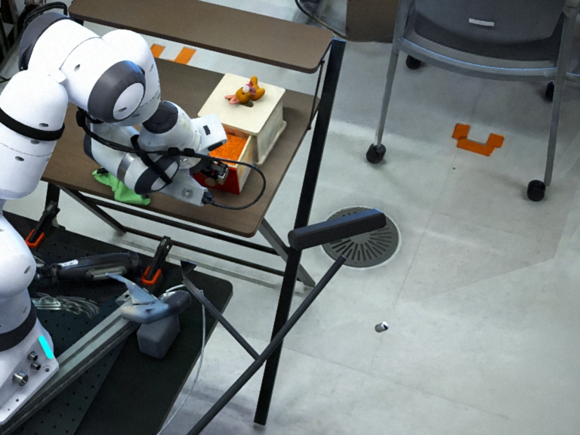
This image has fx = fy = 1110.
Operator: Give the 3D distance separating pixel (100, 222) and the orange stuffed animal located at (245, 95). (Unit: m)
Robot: 1.02 m
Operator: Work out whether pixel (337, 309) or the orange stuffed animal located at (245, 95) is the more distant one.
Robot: Pixel (337, 309)
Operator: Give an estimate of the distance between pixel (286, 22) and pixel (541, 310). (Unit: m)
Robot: 1.11 m
